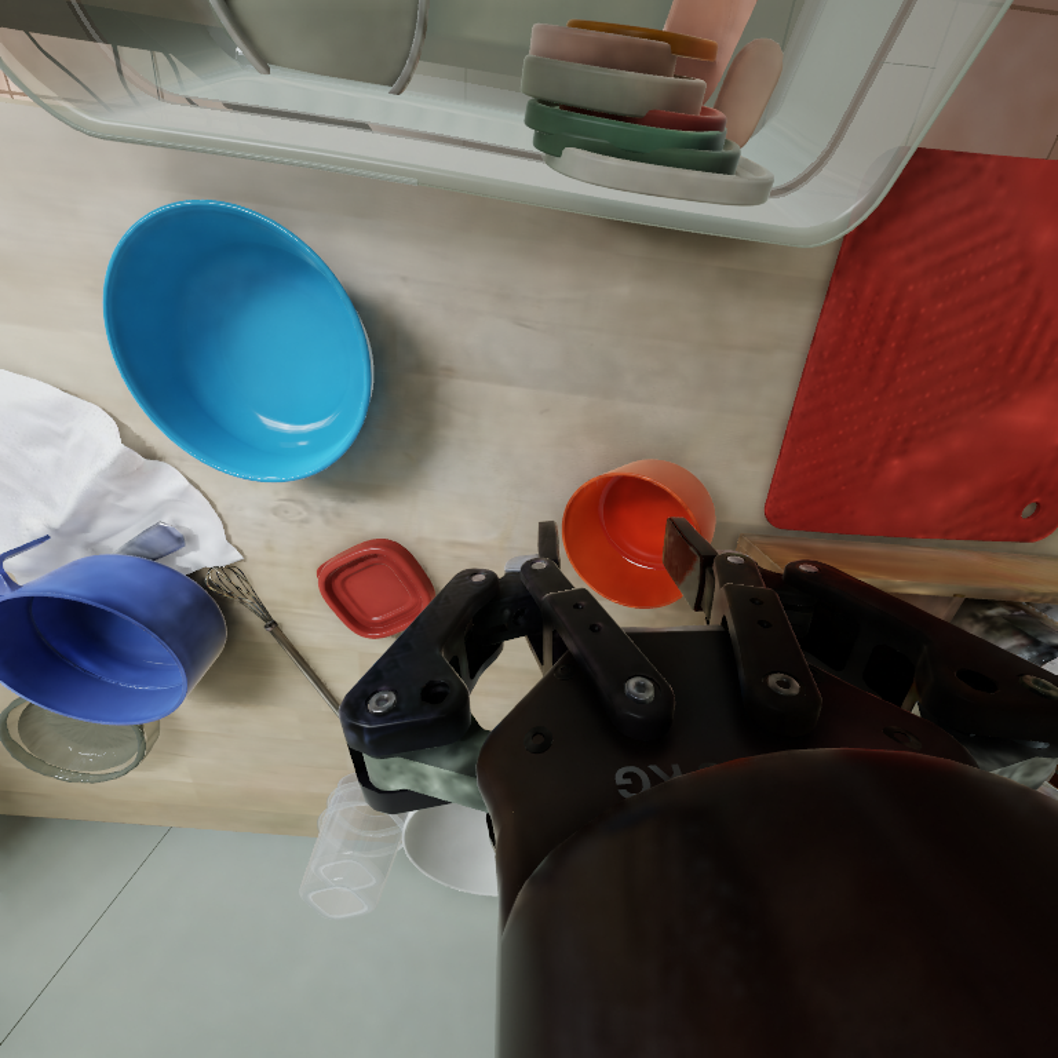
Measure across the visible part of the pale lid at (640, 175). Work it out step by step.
Actual span ~ 9.5 cm
Edges: (556, 172), (774, 182)
Apparent span = sqrt((774 - 556)**2 + (182 - 172)**2) = 218 px
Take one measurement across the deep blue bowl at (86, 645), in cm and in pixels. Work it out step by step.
Actual span ~ 11.2 cm
Edges: (83, 720), (123, 555)
Apparent span = sqrt((123 - 83)**2 + (720 - 555)**2) = 170 px
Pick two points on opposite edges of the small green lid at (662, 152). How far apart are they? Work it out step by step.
Actual span ~ 8.8 cm
Edges: (535, 148), (739, 156)
Apparent span = sqrt((739 - 535)**2 + (156 - 148)**2) = 204 px
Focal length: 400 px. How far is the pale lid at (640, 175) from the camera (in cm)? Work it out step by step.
Distance from the camera = focal length * actual span / apparent span = 400 * 9.5 / 218 = 17.4 cm
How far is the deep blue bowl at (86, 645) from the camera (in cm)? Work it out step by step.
Distance from the camera = focal length * actual span / apparent span = 400 * 11.2 / 170 = 26.4 cm
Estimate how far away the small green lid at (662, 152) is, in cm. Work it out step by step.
Distance from the camera = focal length * actual span / apparent span = 400 * 8.8 / 204 = 17.3 cm
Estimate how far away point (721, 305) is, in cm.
20.6
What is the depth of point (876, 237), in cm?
19.1
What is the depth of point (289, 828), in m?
0.383
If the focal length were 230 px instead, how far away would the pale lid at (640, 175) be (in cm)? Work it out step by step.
Distance from the camera = focal length * actual span / apparent span = 230 * 9.5 / 218 = 10.0 cm
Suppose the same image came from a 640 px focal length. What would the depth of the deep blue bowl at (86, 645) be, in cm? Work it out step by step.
Distance from the camera = focal length * actual span / apparent span = 640 * 11.2 / 170 = 42.2 cm
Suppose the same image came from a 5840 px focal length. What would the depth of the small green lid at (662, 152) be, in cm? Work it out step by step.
Distance from the camera = focal length * actual span / apparent span = 5840 * 8.8 / 204 = 251.9 cm
